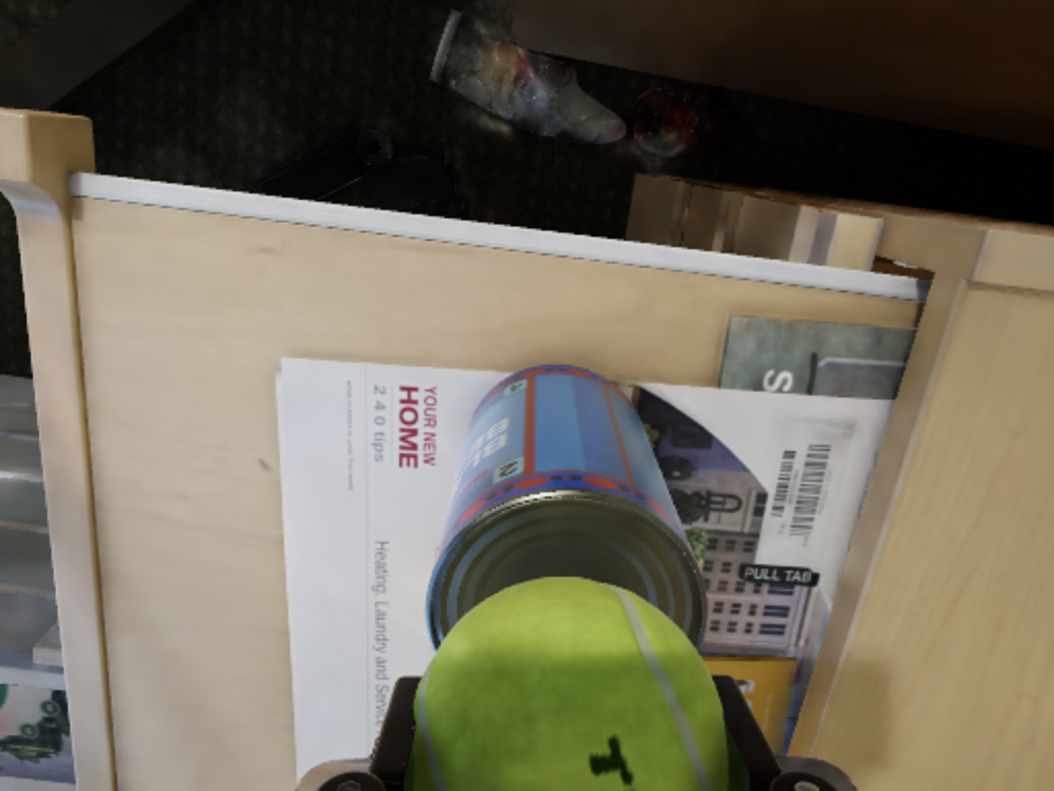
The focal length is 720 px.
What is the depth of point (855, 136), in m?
0.916
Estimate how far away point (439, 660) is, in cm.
14.4
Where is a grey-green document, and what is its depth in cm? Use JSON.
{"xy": [758, 361], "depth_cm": 28.2}
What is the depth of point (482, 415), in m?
0.261
